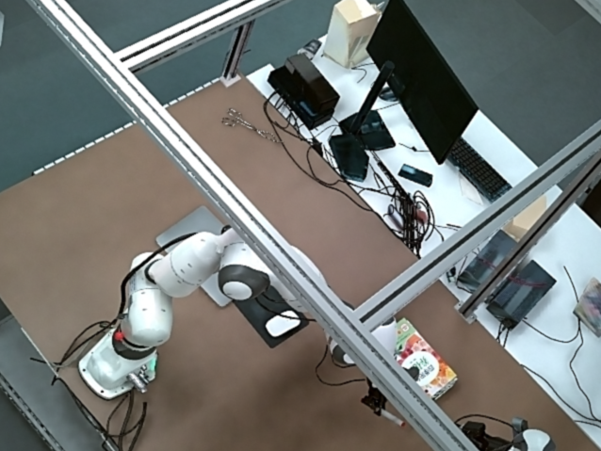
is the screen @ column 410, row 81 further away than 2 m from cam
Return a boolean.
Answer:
True
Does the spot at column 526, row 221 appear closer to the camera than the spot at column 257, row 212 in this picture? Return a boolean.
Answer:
False
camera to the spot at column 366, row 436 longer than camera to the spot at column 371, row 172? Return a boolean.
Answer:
False
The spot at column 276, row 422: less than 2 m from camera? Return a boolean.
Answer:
False
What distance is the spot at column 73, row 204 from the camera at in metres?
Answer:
Approximately 3.07 m.
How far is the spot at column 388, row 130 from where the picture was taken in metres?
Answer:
It's roughly 3.62 m from the lens.
